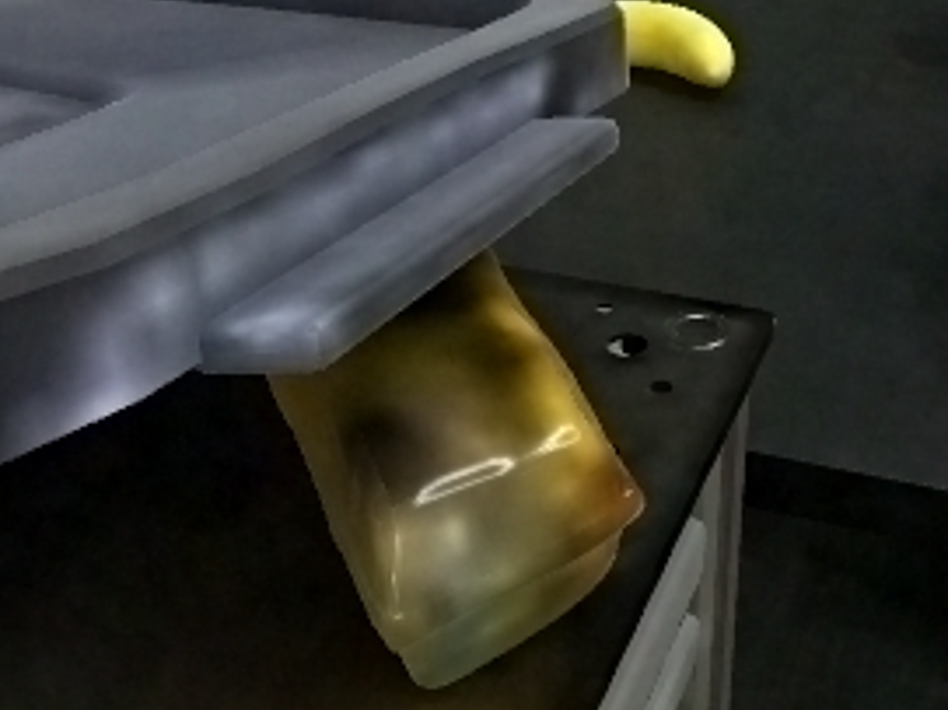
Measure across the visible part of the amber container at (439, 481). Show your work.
True size ≈ 4.7 cm
Edges: (336, 543), (583, 397)
Size in pixels = √((583 − 336)² + (543 − 397)²) = 287 px
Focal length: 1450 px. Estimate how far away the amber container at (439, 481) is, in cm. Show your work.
Depth = focal length × true size ÷ size in pixels = 1450 × 4.7 ÷ 287 = 23.7 cm
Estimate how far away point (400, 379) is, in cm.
25.1
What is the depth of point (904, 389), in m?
0.458
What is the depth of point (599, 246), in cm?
52.8
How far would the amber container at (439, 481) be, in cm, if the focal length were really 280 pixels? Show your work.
Depth = focal length × true size ÷ size in pixels = 280 × 4.7 ÷ 287 = 4.6 cm
